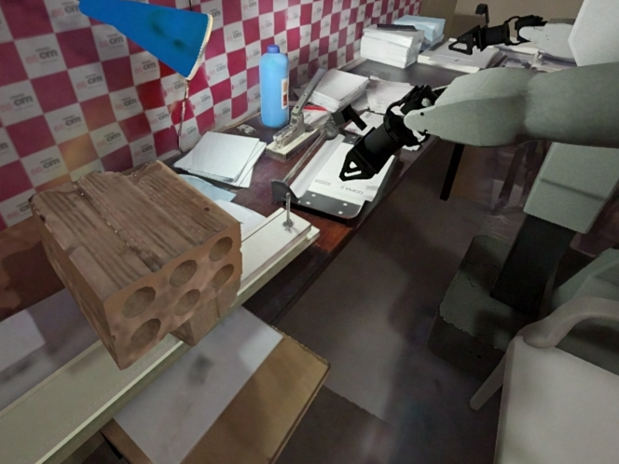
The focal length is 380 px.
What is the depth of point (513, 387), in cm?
90.1
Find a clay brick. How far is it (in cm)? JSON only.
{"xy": [117, 275], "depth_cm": 31.3}
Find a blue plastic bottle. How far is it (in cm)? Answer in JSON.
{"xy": [269, 80], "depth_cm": 99.8}
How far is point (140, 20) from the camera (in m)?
0.595
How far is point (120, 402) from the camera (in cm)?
43.3
